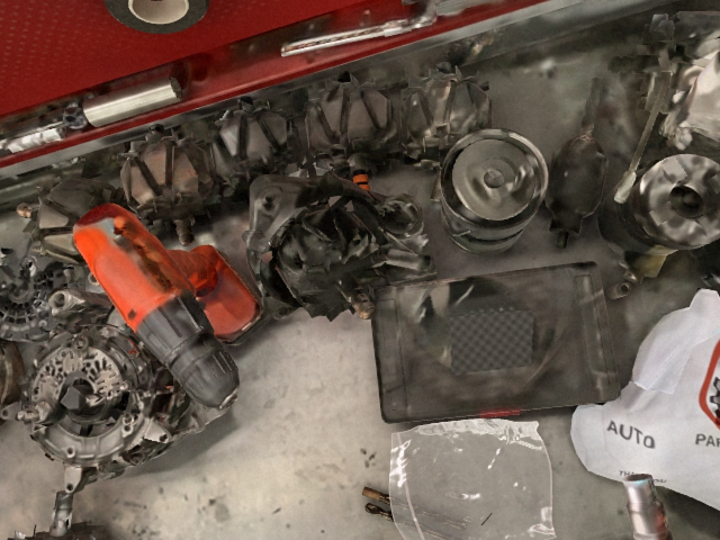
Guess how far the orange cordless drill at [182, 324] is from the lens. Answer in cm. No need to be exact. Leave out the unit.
38

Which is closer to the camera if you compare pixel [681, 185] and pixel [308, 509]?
pixel [681, 185]

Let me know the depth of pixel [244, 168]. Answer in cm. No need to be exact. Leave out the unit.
54

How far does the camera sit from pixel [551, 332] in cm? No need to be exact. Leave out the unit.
49

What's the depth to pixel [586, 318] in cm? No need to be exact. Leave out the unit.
49

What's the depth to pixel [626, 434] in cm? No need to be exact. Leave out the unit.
47

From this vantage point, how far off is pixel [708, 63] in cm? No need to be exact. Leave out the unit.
47

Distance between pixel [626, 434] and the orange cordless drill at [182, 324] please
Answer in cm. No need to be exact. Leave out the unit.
37

